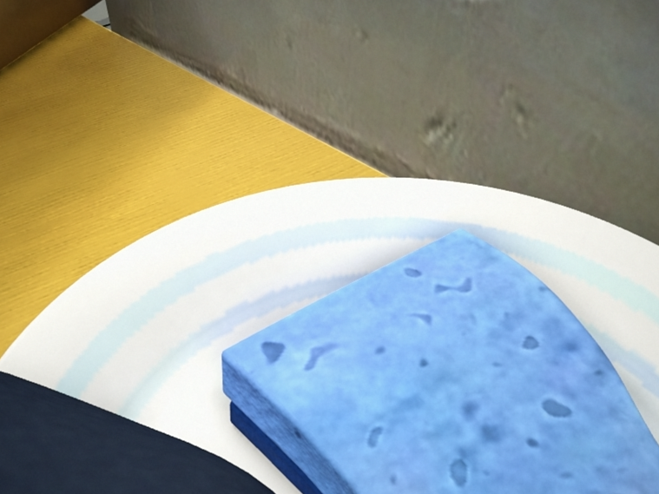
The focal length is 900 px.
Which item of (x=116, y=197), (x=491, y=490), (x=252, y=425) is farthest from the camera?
(x=116, y=197)

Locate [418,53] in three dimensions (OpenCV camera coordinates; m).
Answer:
(0.028, -0.061, 0.282)

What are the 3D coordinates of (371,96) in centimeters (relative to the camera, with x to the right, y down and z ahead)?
(1.4, -5.2, 31.1)

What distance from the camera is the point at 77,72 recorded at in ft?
1.380

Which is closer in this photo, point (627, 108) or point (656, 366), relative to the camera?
point (656, 366)

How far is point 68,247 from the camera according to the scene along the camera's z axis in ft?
0.946

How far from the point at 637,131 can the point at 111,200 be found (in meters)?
0.177

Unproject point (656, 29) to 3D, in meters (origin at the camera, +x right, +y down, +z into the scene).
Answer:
(0.076, -0.050, 0.210)

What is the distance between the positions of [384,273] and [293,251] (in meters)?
0.030

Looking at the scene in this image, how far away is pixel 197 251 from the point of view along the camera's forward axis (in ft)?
0.662

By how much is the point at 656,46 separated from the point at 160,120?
0.701ft

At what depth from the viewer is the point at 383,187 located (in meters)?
0.219

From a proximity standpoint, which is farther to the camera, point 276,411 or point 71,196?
point 71,196

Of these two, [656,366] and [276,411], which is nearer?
[276,411]

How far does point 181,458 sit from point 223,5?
28.3 centimetres

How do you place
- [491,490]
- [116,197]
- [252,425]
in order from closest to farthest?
[491,490]
[252,425]
[116,197]

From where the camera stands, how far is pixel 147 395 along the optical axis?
0.185 meters

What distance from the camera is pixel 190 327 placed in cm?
19.6

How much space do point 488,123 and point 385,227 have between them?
72 mm

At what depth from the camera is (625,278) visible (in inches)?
7.92

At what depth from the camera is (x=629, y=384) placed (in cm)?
19.4

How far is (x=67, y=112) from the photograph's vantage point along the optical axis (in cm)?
38.2

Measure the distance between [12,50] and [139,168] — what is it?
0.481 feet
